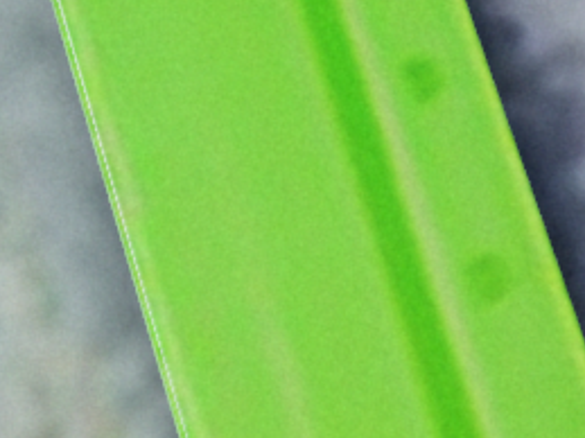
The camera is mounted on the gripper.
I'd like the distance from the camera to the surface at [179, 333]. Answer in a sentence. That's 21.3 cm.
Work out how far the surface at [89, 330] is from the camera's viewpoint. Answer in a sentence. Its depth is about 23.1 cm.
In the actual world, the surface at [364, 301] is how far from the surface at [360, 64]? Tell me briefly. Best guess: 2.9 cm.
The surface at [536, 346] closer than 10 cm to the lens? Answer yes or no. No
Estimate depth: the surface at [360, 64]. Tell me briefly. Roughly 22.3 cm from the viewpoint.
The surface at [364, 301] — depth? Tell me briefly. Estimated at 21.5 cm.
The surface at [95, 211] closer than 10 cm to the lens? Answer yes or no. No
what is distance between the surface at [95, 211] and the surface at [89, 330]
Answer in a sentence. I'd say 1.5 cm.
